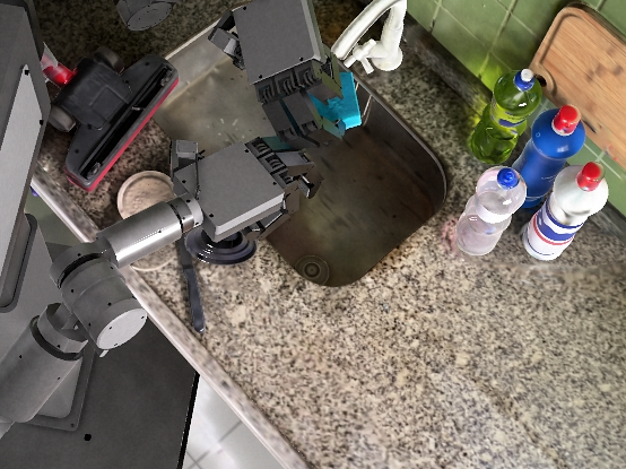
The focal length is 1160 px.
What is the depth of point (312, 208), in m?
1.842
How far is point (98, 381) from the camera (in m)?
2.113
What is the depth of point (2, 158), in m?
1.229
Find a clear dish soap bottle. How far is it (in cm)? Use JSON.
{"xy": [480, 215], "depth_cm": 154.5}
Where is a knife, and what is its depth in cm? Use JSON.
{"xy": [194, 300], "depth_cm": 160.5}
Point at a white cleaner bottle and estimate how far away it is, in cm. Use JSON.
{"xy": [567, 216], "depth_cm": 151.4}
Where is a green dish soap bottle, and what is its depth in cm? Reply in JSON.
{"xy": [503, 123], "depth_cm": 160.1}
